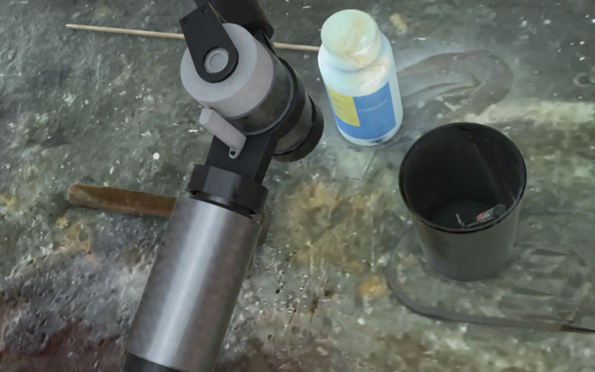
Of the black cup at (x=489, y=172) and the spot at (x=242, y=243), the camera is closer to the spot at (x=242, y=243).
Of the white bottle at (x=366, y=113) and the thin pale wooden stick at (x=124, y=31), the camera is closer to the white bottle.
Of the spot at (x=207, y=90) and the spot at (x=388, y=77), the camera is closer to the spot at (x=207, y=90).
Of the spot at (x=496, y=234) and the spot at (x=269, y=89), the camera is closer to the spot at (x=269, y=89).
